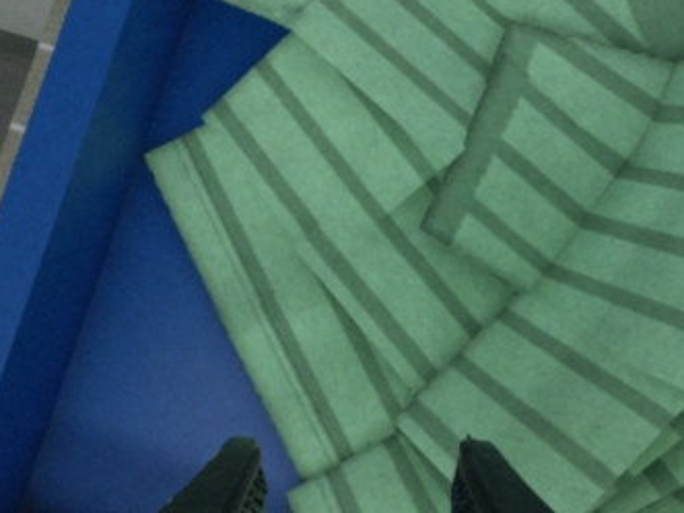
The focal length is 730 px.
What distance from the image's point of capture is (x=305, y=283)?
31.1 cm

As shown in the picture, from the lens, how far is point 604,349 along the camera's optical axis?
10.00 inches

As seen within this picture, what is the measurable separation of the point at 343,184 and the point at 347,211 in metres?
0.01

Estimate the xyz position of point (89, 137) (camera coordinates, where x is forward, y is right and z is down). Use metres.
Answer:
(0.276, -0.093, -0.044)

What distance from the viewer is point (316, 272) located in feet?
1.00

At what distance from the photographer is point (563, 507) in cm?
22.5

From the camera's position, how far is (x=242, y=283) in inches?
12.29

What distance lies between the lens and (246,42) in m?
0.33

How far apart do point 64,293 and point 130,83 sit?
0.09 meters

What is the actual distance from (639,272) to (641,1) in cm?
11.9

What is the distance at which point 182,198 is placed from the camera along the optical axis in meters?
0.32

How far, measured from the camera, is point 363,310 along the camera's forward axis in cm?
30.0

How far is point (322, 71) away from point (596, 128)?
0.378 feet

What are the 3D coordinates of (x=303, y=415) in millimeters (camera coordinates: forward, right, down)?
(304, -16, 67)

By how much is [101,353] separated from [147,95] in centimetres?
11.2

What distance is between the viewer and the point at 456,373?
0.28m

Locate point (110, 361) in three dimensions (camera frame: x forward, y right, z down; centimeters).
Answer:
(31.7, -10.0, 4.6)

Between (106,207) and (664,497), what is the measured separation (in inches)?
9.39
